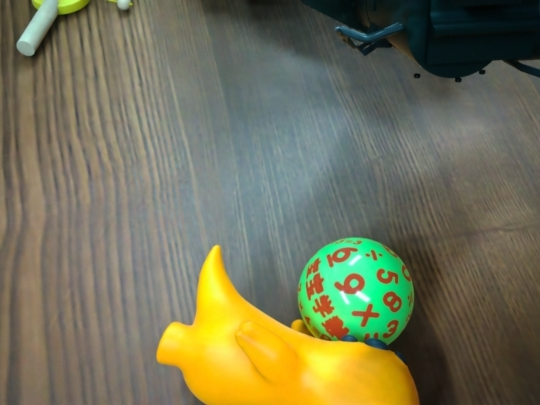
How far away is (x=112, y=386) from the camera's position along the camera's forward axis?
0.456m

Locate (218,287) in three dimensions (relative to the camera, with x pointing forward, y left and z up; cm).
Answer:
(43.4, 2.8, -4.7)

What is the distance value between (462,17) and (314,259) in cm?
15.3

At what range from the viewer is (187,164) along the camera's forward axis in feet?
1.838

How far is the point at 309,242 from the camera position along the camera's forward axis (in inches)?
20.37

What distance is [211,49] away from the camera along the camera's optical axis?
0.635 m

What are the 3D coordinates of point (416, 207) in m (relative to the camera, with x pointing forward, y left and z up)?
(0.534, -0.099, -0.003)

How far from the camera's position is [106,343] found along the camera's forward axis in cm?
47.3

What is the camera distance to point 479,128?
22.79 inches

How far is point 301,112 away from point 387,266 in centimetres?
19.4

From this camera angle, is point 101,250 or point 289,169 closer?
point 101,250

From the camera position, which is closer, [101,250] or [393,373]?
[393,373]

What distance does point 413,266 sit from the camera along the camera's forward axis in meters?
0.505

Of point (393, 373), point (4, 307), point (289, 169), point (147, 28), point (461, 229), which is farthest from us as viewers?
point (147, 28)

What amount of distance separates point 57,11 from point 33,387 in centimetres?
33.1

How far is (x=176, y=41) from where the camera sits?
642mm

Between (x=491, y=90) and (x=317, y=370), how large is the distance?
307 mm
